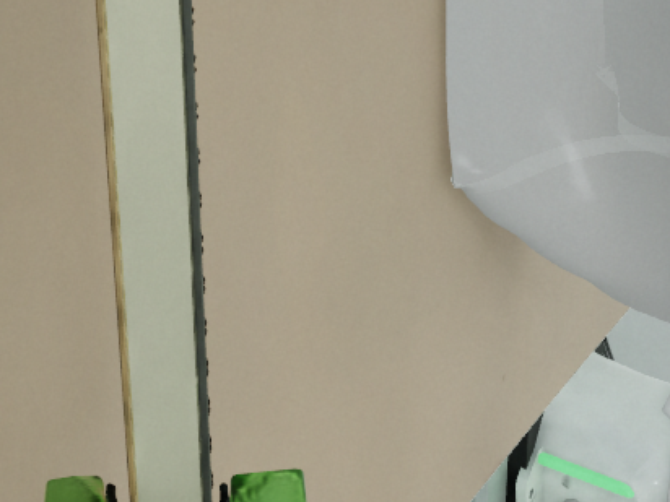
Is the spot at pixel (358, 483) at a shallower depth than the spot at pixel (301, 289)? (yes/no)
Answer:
no
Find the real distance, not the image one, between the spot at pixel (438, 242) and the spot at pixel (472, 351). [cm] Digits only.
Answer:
7.7
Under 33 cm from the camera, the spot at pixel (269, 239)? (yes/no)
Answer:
no
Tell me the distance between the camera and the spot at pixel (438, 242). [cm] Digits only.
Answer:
57.5
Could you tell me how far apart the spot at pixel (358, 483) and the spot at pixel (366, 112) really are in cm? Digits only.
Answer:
14.6
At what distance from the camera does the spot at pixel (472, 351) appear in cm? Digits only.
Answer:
63.3
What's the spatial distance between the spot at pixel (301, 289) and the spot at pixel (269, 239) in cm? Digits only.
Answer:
3.2
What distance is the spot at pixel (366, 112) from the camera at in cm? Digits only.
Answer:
49.7
